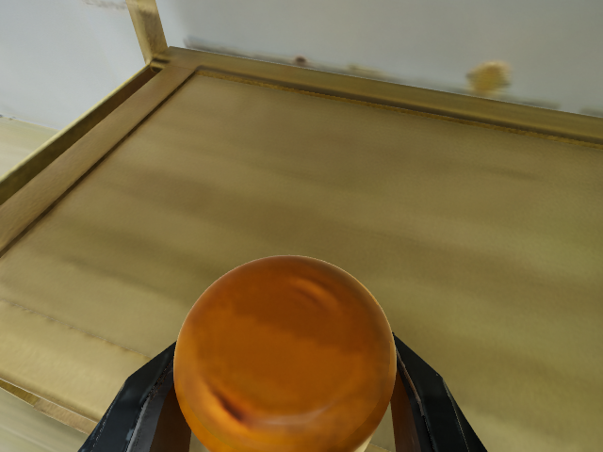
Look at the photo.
Question: The spot at (114,26) is how far from the camera in meters?
Answer: The depth is 0.322 m.

Question: is the camera less than 0.2 m away from the spot at (179,390)
Return a boolean.
Answer: True

Question: What's the 3D distance the spot at (438,7) to the spot at (179,390) in meters?
Answer: The distance is about 0.230 m.

Question: Please compute the straight-line distance between the spot at (170,123) and the spot at (268,102). Answer in meters.
Answer: Somewhere around 0.060 m.

Question: Where along the depth axis is the spot at (268,102), counting from the camera in meters?
Answer: The spot at (268,102) sits about 0.236 m away.

Question: In the actual world, the spot at (356,210) is how far from the spot at (114,26) in meters?
Answer: Looks like 0.285 m.

Question: Which is farther away in this picture, the spot at (356,210) or the spot at (170,123)?
Answer: The spot at (170,123) is the more distant one.

Question: Compute the depth of the spot at (438,7) in camera coordinates. Answer in meters.
Answer: 0.213 m, roughly.

